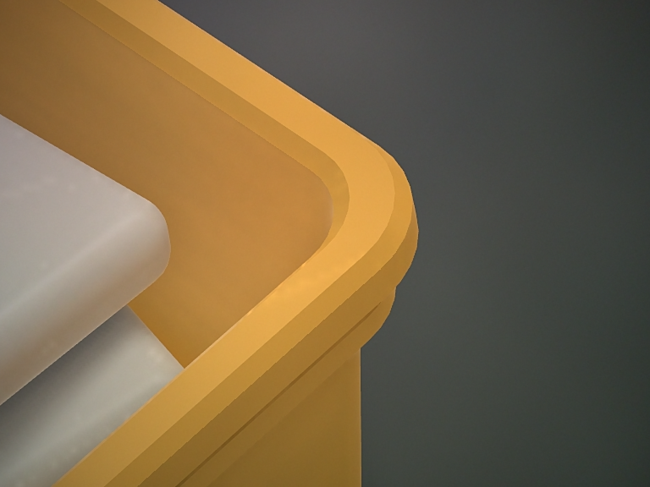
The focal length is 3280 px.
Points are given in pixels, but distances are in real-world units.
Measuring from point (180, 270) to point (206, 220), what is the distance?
2.2 cm

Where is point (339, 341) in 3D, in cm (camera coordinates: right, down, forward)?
(0.2, 1.6, 52.3)

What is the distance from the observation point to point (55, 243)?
0.540 metres

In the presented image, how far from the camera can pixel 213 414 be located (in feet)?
1.640

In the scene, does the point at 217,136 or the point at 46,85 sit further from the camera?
the point at 46,85

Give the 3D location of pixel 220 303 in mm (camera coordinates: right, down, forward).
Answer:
(-19, 11, 583)

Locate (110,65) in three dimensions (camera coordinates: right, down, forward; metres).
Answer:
(-0.037, -0.030, 0.561)

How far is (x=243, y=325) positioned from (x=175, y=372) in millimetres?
43

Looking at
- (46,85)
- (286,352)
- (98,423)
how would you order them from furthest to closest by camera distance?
(46,85) → (98,423) → (286,352)

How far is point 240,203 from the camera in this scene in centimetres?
55.4

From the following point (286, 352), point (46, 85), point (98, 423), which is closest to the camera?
point (286, 352)

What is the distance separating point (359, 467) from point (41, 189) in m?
0.075

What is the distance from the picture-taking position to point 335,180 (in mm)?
524

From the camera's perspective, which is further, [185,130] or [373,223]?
[185,130]

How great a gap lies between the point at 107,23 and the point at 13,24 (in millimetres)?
32

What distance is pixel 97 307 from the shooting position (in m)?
0.540

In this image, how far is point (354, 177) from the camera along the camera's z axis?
522 millimetres

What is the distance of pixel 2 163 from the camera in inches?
21.88

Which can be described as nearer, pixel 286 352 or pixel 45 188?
pixel 286 352

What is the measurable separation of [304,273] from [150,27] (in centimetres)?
6.2

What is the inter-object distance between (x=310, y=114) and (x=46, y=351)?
58 mm

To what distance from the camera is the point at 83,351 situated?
1.807 feet

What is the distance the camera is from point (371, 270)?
1.681 ft
